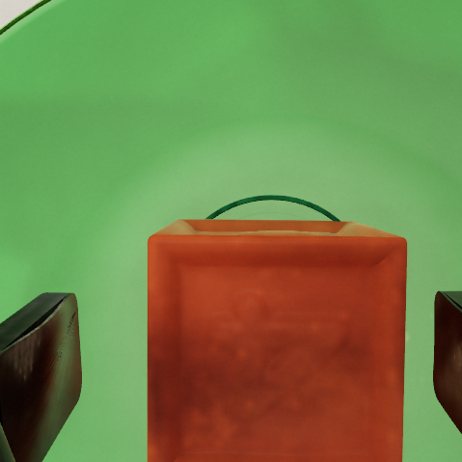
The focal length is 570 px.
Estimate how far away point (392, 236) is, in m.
0.117
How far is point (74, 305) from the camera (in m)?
0.112
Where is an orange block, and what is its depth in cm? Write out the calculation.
Location: (242, 315)
Endpoints: (147, 354), (404, 355)
Size in the image = √((404 − 147)² + (355 − 354)²) = 257 px
Real size ≈ 5.3 cm
Distance = focal length × real size ÷ size in the image = 570 × 5.3 ÷ 257 = 11.8 cm
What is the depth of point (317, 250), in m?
0.116
